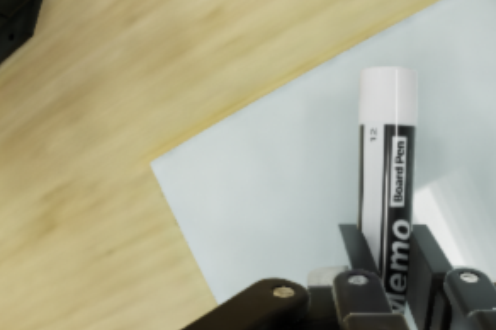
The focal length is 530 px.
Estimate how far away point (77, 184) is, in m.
0.228
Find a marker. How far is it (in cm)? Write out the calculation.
Pixel: (377, 221)
Endpoints: (358, 191), (414, 192)
Span in pixels = sqrt((414 - 358)^2 + (192 - 191)^2) = 56 px
True span: about 1.7 cm
Distance from the camera = focal length * true span / span in pixels = 530 * 1.7 / 56 = 16.1 cm
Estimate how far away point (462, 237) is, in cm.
18.7
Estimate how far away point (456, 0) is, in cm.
18.6
